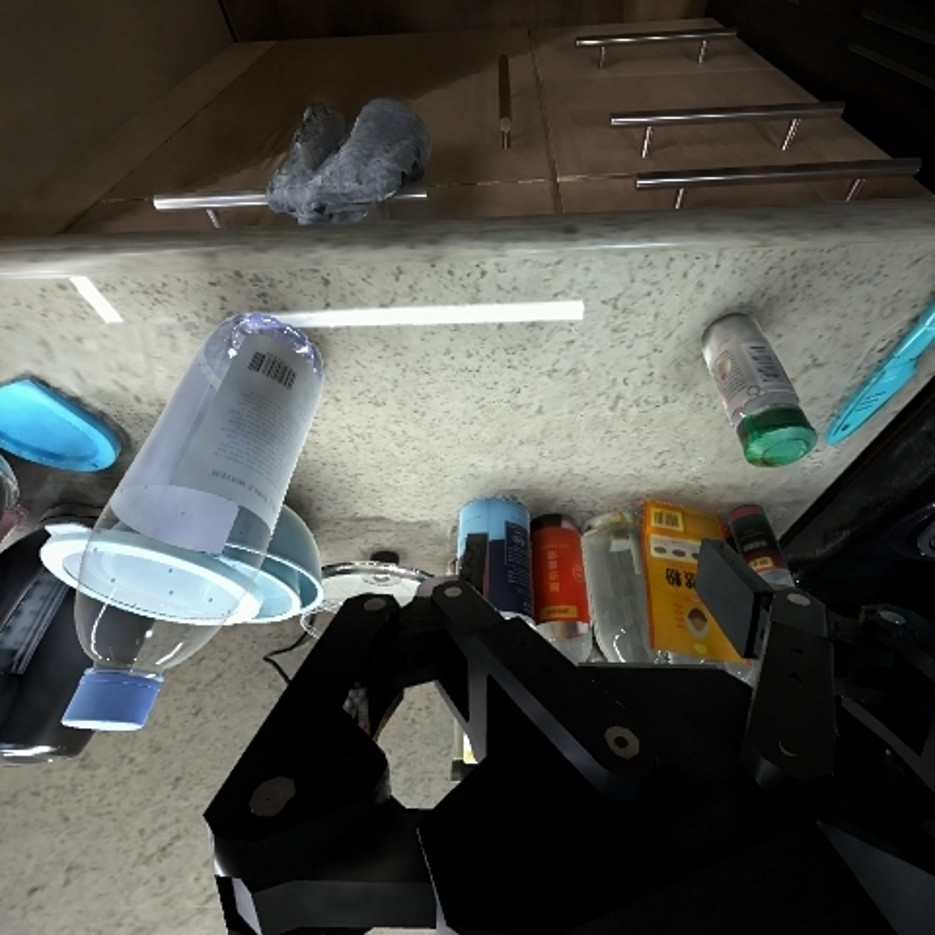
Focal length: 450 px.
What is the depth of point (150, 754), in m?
0.648
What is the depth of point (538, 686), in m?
0.079
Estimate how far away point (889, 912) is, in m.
0.032
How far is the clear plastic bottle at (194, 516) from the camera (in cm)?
25.6
